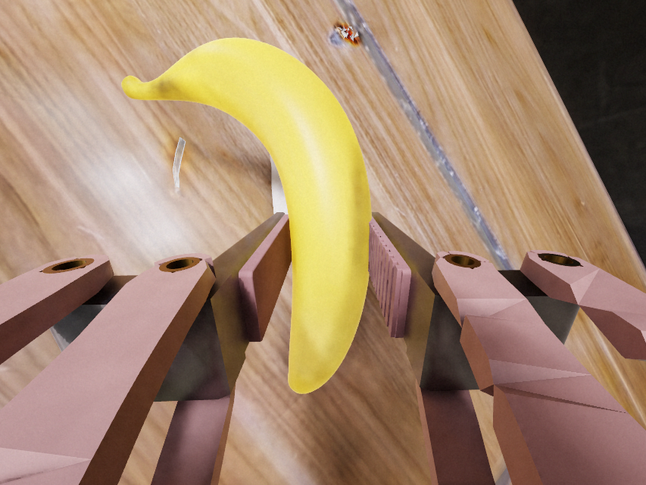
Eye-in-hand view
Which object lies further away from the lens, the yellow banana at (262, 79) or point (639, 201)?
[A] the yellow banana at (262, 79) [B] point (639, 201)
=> [B]
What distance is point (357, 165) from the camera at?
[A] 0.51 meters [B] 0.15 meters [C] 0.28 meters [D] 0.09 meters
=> [D]
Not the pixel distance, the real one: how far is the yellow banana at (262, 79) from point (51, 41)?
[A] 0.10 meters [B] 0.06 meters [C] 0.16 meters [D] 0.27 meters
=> [C]
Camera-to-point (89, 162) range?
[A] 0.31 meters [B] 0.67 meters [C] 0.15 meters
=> [C]
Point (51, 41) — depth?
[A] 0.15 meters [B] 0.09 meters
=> [A]
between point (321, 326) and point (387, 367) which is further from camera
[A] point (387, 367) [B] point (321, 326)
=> [A]
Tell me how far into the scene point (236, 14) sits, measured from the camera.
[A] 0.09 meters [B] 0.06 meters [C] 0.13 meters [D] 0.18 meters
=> [D]
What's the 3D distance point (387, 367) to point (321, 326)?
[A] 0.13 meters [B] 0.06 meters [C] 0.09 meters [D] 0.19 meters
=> [A]
